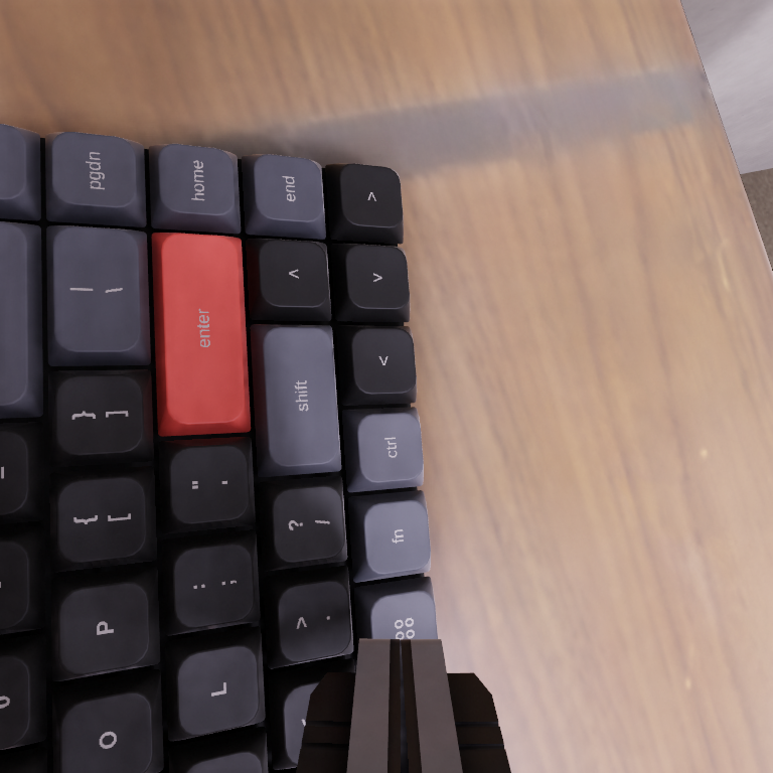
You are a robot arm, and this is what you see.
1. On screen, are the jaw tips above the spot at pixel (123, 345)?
No
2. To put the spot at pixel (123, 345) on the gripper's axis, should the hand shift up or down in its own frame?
Up
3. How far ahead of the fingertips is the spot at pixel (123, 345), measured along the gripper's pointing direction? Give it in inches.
Approx. 1.3 inches
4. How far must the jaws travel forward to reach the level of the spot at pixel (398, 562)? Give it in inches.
Approx. 1.5 inches
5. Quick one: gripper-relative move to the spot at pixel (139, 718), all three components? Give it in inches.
1.8 inches to the left, 0.4 inches down, 0.4 inches forward
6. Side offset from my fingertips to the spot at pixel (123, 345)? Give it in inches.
2.1 inches to the left
